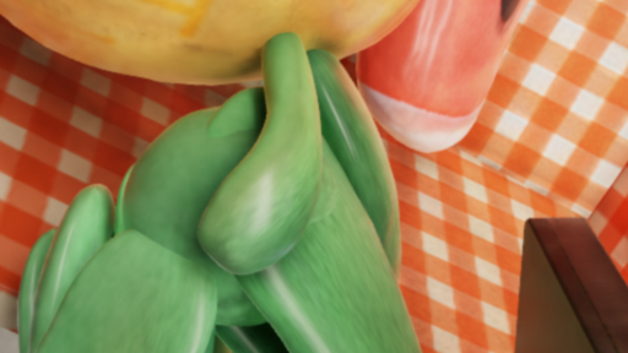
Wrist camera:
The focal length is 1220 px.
Question: What's the camera's distance to pixel (x=65, y=152)?
A. 28.3 centimetres
B. 43.9 centimetres
C. 18.2 centimetres
Answer: C.

Question: Need to know if pixel (x=455, y=245) is further from the camera than pixel (x=344, y=6).
A. No
B. Yes
Answer: B.

Question: Report the depth value at pixel (x=513, y=103).
A. 24.1 centimetres
B. 13.0 centimetres
Answer: A.

Question: Of pixel (x=525, y=43) and pixel (x=347, y=195), which lies nearer to the camera?
A. pixel (x=347, y=195)
B. pixel (x=525, y=43)
Answer: A.

Question: camera to pixel (x=556, y=155) distance pls
A. 14.5 centimetres
B. 24.5 centimetres
C. 41.2 centimetres
D. 69.5 centimetres
Answer: B.

